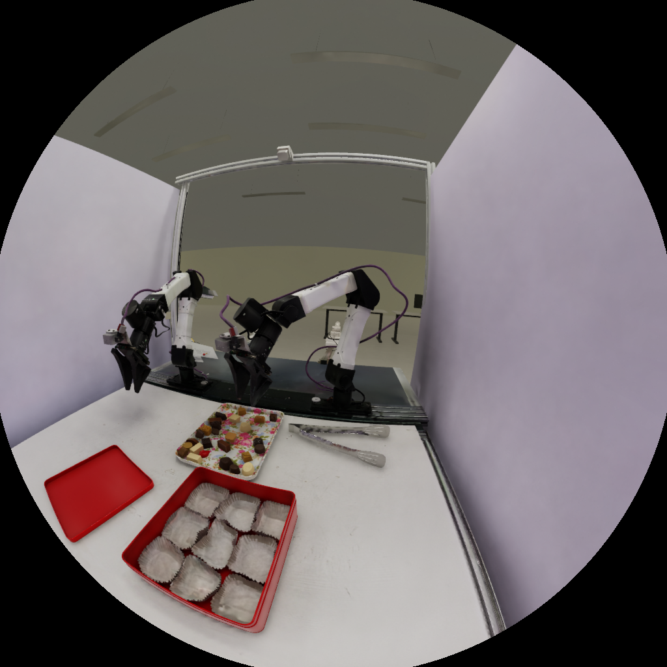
- Length of the straight line joining the paper cup located at (x=174, y=547) and the red box lid located at (x=118, y=482)?
- Approx. 8.9in
- Please determine how far apart the spot at (x=147, y=212) and the spot at (x=270, y=438) are.
- Approx. 42.8in
- Camera-to-paper cup located at (x=174, y=547) range?
- Approx. 7.6in
- Please report the distance between the lens and the red box lid located at (x=118, y=482).
- Approx. 10.9in
- As seen in the photo, which lies farther from the camera: the spot at (x=499, y=344) or the spot at (x=147, y=212)?
- The spot at (x=147, y=212)
- For this image, determine the depth of the spot at (x=165, y=298).
- Approx. 23.3in
